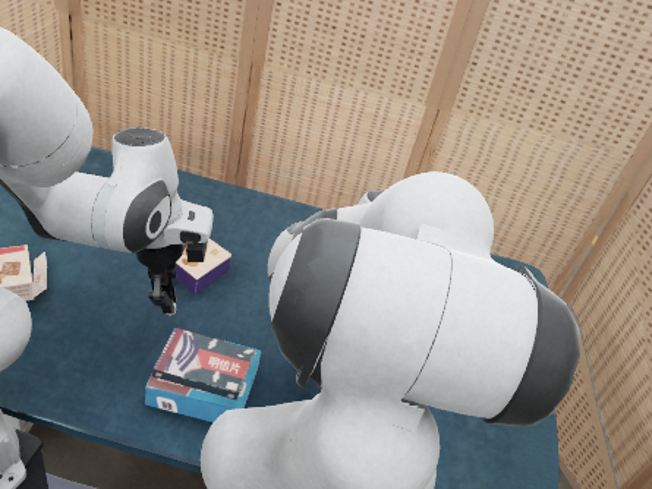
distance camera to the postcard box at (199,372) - 1.11 metres
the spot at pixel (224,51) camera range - 1.77 metres
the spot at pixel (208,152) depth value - 1.99 metres
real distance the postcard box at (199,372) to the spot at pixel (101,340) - 0.23 metres
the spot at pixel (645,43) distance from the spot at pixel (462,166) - 0.51 metres
